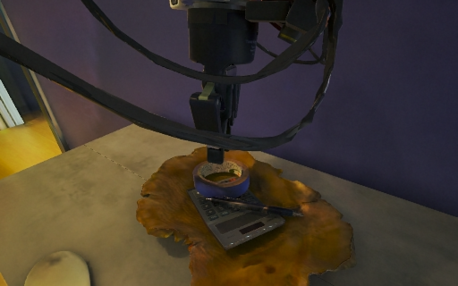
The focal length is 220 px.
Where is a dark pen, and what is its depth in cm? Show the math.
Position in the image: (218, 199)
Edge pixels: (205, 197), (304, 214)
Size in the image = sqrt((304 - 205)^2 + (214 - 197)^2) = 100 px
Real size: about 14.5 cm
Depth = focal length * real size / size in the image = 220 * 14.5 / 100 = 31.9 cm
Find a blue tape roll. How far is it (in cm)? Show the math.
Position in the image: (233, 186)
Edge pixels: (193, 178), (249, 178)
Size in the image = 249 - 193 = 56 px
Real size: about 9.2 cm
Depth = focal length * real size / size in the image = 220 * 9.2 / 56 = 36.1 cm
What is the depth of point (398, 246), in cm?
31.0
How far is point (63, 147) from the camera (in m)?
1.273
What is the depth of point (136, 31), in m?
0.573
